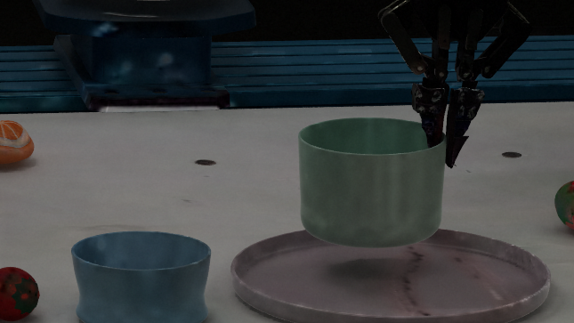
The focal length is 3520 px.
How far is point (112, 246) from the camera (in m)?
2.912
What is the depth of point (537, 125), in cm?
354.3
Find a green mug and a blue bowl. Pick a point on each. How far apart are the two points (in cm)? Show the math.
Green mug: pixel (351, 178), depth: about 293.0 cm
Blue bowl: pixel (158, 285), depth: about 281.9 cm
Difference in the image plane: about 17.3 cm
Depth difference = 293.0 - 281.9 = 11.1 cm
Distance = sqrt(difference in the image plane^2 + depth difference^2) = sqrt(17.3^2 + 11.1^2) = 20.6 cm
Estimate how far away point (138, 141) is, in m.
3.432
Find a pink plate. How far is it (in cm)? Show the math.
Location: (446, 300)
Edges: (231, 283), (550, 281)
Apparent size = sqrt((550 - 231)^2 + (283 - 281)^2) = 319 px
Physical size: about 27.7 cm
Distance = focal length * physical size / apparent size = 3520 * 27.7 / 319 = 305.7 cm
